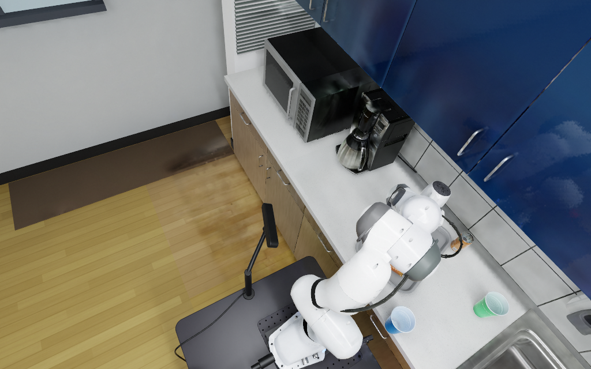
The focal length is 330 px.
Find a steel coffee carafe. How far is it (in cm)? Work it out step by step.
Location: (351, 149)
Edge pixels: (340, 146), (368, 155)
Size in the image = √((368 - 340)² + (155 - 146)²) = 29 px
Actual size ≈ 14.4 cm
Depth = focal length × actual size / size in the image = 330 × 14.4 / 29 = 163.9 cm
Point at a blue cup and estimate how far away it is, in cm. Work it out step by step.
Location: (404, 319)
Edge pixels: (385, 321), (415, 317)
Size in the image = √((415 - 385)² + (321 - 317)²) = 30 px
Actual size ≈ 11.8 cm
Depth = focal length × actual size / size in the image = 330 × 11.8 / 30 = 129.8 cm
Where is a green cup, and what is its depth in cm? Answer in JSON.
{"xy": [488, 308], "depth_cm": 126.8}
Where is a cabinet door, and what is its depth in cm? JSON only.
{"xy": [274, 187], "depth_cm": 204.9}
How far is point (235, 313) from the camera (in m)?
1.302
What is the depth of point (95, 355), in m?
1.862
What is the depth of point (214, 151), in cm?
275.3
